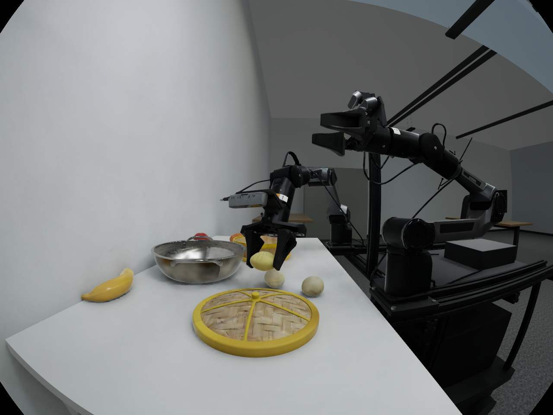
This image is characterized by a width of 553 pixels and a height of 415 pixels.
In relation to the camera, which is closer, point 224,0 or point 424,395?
point 424,395

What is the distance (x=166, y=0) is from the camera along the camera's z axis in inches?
19.22

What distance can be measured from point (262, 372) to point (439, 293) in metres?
0.438

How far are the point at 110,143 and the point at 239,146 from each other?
160.3 centimetres

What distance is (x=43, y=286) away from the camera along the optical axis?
228mm

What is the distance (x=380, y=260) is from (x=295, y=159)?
334 millimetres

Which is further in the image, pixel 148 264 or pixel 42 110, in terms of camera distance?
pixel 148 264

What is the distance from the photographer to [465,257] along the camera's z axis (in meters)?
0.619

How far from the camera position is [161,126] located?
0.663 metres

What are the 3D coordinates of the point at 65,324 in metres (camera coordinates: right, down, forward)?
(-0.355, 0.198, 0.222)

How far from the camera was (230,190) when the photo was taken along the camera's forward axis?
1698 mm

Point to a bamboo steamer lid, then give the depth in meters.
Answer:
(271,334), 0.283 meters

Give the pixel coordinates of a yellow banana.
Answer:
(116, 288)

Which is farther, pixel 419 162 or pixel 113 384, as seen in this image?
pixel 419 162

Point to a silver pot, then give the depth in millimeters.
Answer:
(206, 260), 464 millimeters

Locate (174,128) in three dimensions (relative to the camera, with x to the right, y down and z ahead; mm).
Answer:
(-387, -300, 760)

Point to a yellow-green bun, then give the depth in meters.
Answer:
(263,262), 0.406 meters

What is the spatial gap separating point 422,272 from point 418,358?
16.67 inches

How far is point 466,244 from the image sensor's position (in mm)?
661

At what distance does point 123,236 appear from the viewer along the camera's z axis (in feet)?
1.622

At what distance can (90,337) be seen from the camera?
219 millimetres
